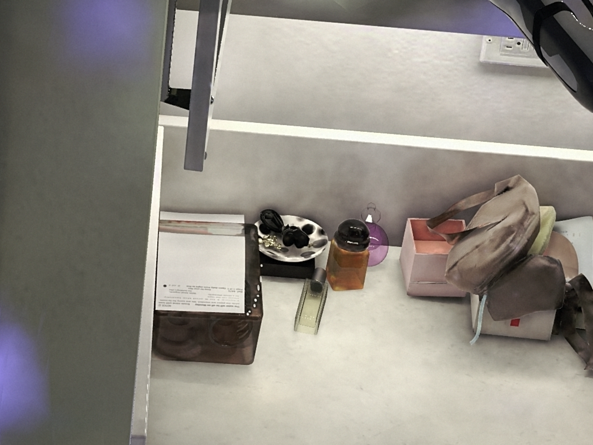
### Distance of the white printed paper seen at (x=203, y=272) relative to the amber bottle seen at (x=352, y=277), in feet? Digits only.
0.7

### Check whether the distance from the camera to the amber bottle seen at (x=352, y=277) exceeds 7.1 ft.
Yes

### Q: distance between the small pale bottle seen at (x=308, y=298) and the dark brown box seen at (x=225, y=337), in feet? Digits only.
0.5

